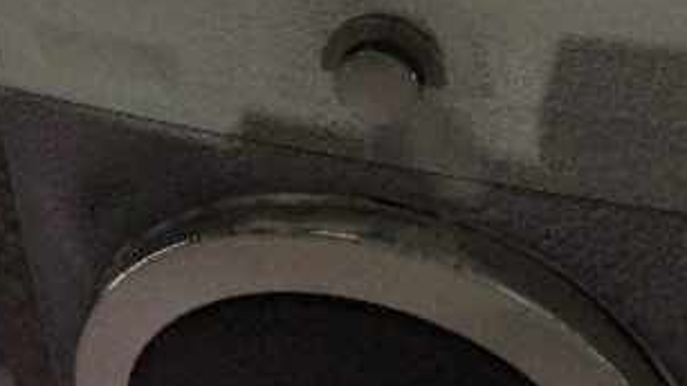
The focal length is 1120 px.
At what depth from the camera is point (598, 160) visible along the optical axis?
0.67m

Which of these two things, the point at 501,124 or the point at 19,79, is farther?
the point at 19,79

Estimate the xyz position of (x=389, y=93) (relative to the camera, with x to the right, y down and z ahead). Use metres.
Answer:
(0.027, -0.060, 0.668)

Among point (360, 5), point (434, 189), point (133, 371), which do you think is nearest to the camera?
point (360, 5)

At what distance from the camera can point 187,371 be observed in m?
0.81

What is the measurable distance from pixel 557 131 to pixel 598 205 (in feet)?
0.18

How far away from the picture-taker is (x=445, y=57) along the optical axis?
0.67 metres

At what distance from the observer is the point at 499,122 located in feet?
2.22

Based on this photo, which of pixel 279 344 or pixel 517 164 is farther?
pixel 279 344

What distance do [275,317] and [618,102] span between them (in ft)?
0.88

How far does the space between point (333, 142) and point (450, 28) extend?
0.363ft

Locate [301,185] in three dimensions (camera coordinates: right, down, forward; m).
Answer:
(-0.028, -0.005, 0.742)

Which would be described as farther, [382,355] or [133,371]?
[133,371]

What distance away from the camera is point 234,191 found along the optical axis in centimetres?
76.2

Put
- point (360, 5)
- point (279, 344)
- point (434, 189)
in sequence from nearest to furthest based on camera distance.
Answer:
point (360, 5)
point (434, 189)
point (279, 344)

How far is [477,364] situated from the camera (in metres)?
0.73

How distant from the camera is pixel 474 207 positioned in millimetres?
712

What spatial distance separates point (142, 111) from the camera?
752mm

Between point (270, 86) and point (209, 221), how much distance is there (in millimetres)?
107

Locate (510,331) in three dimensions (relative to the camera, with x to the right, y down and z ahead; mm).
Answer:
(104, 86, 704)

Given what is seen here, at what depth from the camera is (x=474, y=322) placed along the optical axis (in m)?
0.71

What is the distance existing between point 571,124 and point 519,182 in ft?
0.17

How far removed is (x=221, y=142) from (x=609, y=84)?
0.26m
